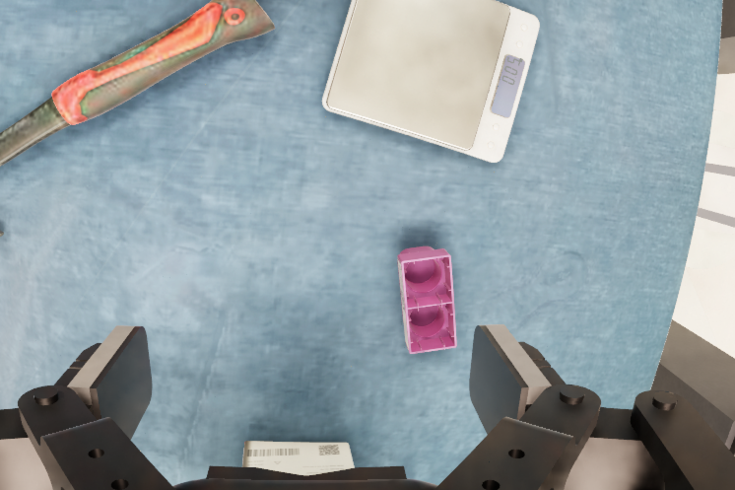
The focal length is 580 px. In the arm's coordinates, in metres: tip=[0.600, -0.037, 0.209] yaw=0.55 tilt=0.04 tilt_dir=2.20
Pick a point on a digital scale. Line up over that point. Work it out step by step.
Digital scale: pixel (406, 50)
Where the gripper would land: (314, 212)
Error right in the image ≈ 0.058 m
Error up in the image ≈ 0.105 m
Image right, in the arm's axes = (cos(yaw), sin(yaw)) = (cos(0.55), sin(0.55)) = (0.853, 0.523)
Image up, in the arm's axes = (-sin(yaw), cos(yaw)) = (-0.523, 0.853)
Move = error right × image right + error up × image up = 0.058 × (0.853, 0.523) + 0.105 × (-0.523, 0.853) = (-0.005, 0.120) m
New position = tip + move = (0.600, -0.037) + (-0.005, 0.120) = (0.595, 0.083) m
Length of the move = √((-0.005)² + 0.120²) = 0.120 m
Lined up already (within 0.02 m)? 0.120 ≥ 0.02, so no
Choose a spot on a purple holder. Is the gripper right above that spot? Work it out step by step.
Purple holder: pixel (418, 285)
Where the gripper would land: (314, 212)
Error right in the image ≈ 0.070 m
Error up in the image ≈ -0.049 m
Image right, in the arm's axes = (cos(yaw), sin(yaw)) = (cos(0.55), sin(0.55)) = (0.853, 0.523)
Image up, in the arm's axes = (-sin(yaw), cos(yaw)) = (-0.523, 0.853)
Move = error right × image right + error up × image up = 0.070 × (0.853, 0.523) + (-0.049) × (-0.523, 0.853) = (0.085, -0.005) m
New position = tip + move = (0.600, -0.037) + (0.085, -0.005) = (0.685, -0.042) m
Length of the move = √(0.085² + (-0.005)²) = 0.085 m
Lined up (within 0.02 m)? 0.085 ≥ 0.02, so no
